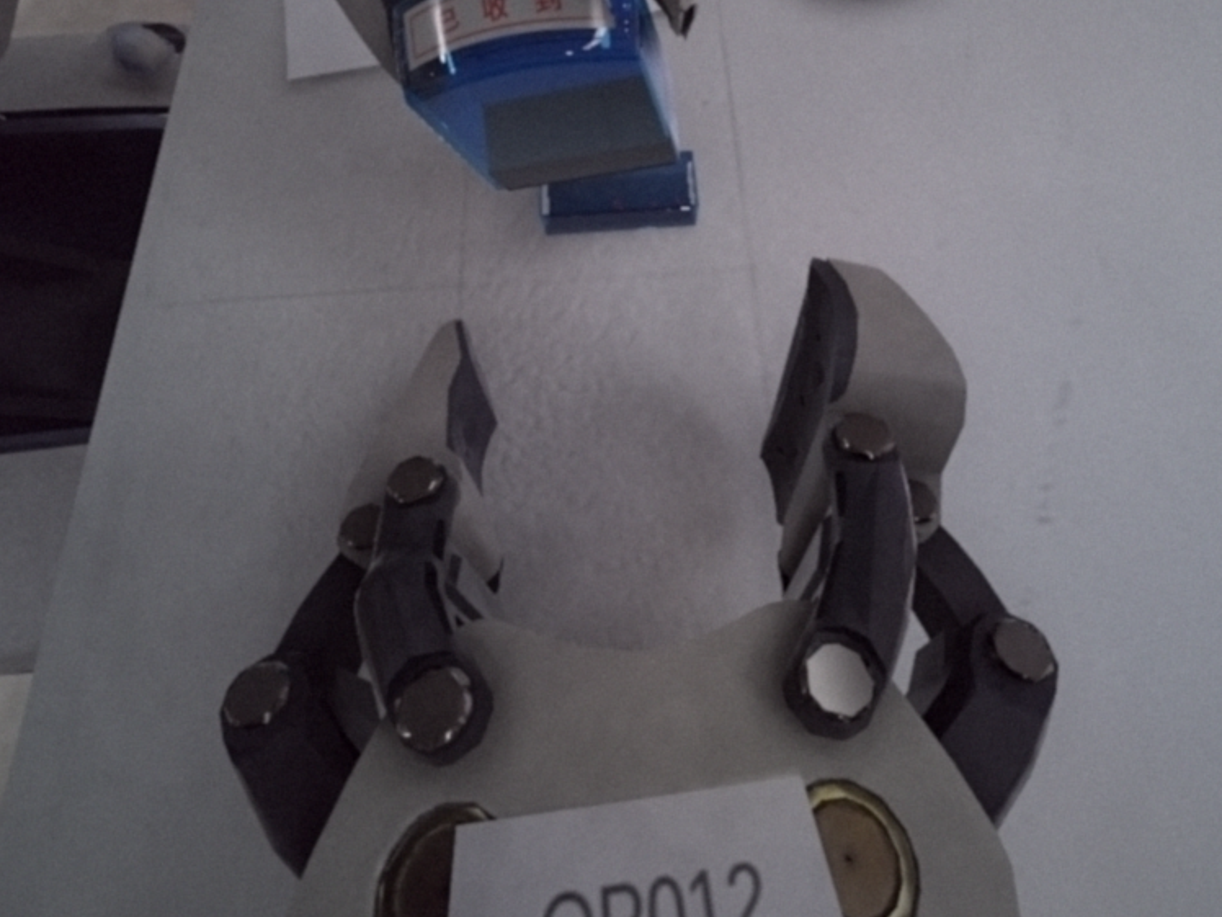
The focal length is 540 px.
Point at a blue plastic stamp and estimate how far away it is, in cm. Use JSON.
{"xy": [570, 26], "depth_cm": 8.9}
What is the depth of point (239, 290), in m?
0.17
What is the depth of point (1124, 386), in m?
0.16
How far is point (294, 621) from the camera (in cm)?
8.1
